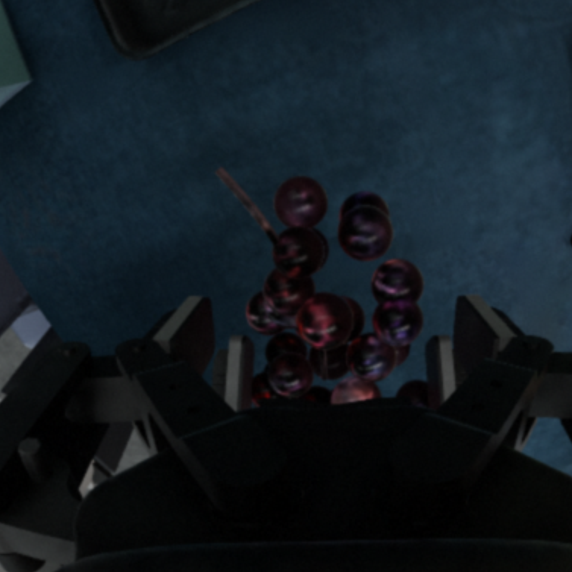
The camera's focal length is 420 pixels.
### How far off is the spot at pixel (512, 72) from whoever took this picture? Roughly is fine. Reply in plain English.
Around 20 cm.

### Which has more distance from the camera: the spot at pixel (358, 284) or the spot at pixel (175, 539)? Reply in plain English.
That would be the spot at pixel (358, 284).

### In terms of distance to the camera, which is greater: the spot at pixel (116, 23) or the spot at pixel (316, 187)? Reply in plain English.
The spot at pixel (116, 23) is more distant.

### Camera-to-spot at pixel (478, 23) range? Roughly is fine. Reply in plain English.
It's 19 cm away.

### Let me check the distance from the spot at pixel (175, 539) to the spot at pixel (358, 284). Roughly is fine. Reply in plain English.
I get 25 cm.

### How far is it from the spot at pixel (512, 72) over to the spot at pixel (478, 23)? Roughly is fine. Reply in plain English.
That's roughly 4 cm.

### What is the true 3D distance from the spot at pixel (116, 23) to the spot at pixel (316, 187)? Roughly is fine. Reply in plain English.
Around 15 cm, point to point.

